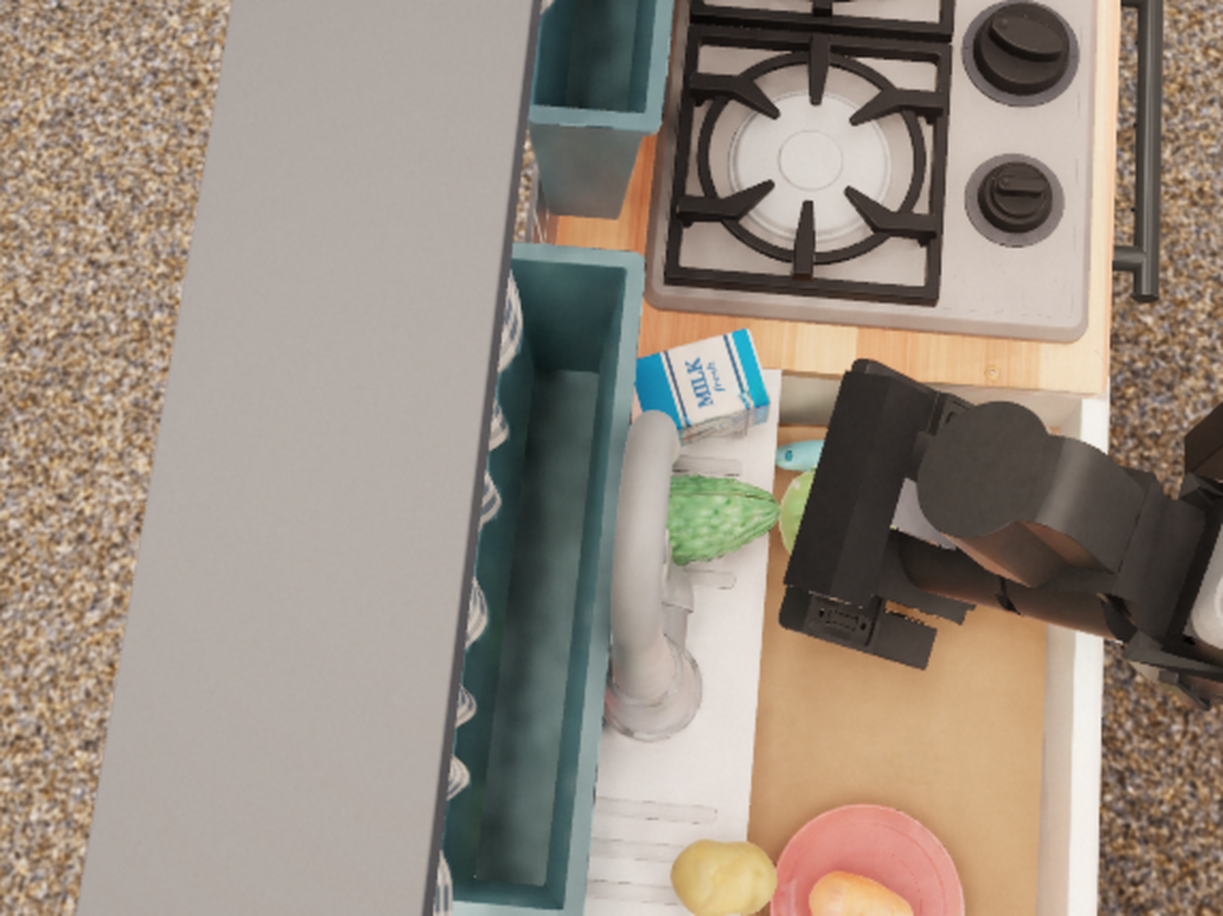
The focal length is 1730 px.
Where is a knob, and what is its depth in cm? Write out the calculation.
Pixel: (1008, 39)
Edges: (973, 49), (1069, 49)
Apparent span = 1069 - 973 = 96 px
Physical span: about 4.7 cm
Depth = focal length * physical span / apparent span = 1730 * 4.7 / 96 = 84.7 cm
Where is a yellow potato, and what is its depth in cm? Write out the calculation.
Pixel: (733, 870)
Edges: (670, 877), (776, 877)
Apparent span = 776 - 670 = 106 px
Physical span: about 4.6 cm
Depth = focal length * physical span / apparent span = 1730 * 4.6 / 106 = 75.1 cm
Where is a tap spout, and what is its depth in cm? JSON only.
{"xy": [632, 645], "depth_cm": 61.6}
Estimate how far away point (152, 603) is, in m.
0.287
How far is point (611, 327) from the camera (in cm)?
72.9
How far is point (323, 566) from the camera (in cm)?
28.9
